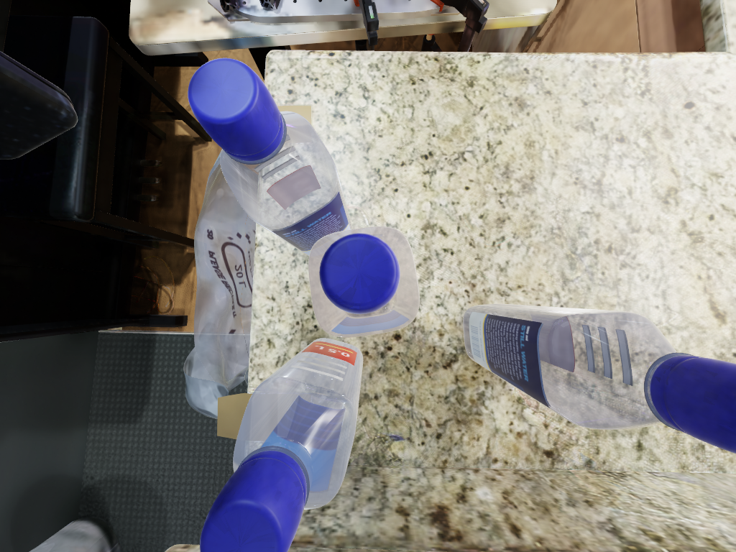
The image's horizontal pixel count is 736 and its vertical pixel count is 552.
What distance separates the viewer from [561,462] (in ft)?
0.797

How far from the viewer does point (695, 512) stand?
196 mm

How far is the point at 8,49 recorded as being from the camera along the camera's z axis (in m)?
0.687

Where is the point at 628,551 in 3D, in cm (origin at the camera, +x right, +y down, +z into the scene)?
(18.4, 19.5, 16.4)

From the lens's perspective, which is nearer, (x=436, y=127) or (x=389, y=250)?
(x=389, y=250)

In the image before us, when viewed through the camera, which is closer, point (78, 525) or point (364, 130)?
point (364, 130)

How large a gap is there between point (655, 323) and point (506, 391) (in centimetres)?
18.0

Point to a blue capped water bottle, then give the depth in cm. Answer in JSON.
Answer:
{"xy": [279, 412], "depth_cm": 11.2}

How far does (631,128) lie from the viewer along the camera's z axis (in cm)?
27.3

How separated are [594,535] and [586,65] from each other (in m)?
0.470

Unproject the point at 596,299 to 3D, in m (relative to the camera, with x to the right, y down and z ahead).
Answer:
(0.252, 0.026, 0.257)

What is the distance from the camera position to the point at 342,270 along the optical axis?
0.080 m

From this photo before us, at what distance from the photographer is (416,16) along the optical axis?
0.371 meters

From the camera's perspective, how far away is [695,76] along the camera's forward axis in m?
0.277

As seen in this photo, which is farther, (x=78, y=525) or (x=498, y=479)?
(x=78, y=525)

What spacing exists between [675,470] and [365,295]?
40.8 cm

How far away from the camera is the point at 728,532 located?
17.9cm

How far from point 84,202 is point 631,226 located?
118.6cm
